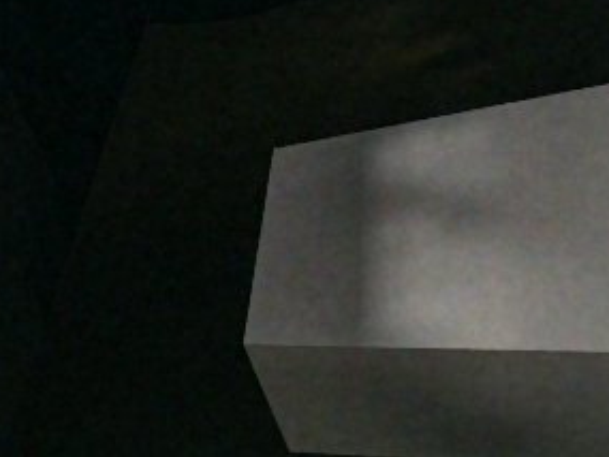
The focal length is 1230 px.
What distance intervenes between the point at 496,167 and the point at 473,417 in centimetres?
5.8

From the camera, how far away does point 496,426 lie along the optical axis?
227 millimetres

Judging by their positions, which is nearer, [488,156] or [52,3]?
[488,156]

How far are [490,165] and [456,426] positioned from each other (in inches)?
2.36

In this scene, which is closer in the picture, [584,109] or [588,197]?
[588,197]

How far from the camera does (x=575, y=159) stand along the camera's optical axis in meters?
0.25

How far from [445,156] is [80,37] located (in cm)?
24.0

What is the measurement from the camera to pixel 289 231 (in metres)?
0.26

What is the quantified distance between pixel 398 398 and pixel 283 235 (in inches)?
1.92

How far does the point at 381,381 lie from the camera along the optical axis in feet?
0.76

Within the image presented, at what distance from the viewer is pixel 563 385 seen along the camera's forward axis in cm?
21.5

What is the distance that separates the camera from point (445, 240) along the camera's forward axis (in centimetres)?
24.4

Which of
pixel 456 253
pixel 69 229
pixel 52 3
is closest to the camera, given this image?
pixel 456 253

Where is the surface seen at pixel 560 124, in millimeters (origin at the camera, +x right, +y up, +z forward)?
(56, 23, 266)

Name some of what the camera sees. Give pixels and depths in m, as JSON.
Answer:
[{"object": "rectangular block", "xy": [439, 250], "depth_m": 0.242}]

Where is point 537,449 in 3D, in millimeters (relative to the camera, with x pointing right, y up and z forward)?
(43, -41, 227)

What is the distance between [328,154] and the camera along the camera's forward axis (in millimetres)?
284

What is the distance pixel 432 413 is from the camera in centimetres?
23.1
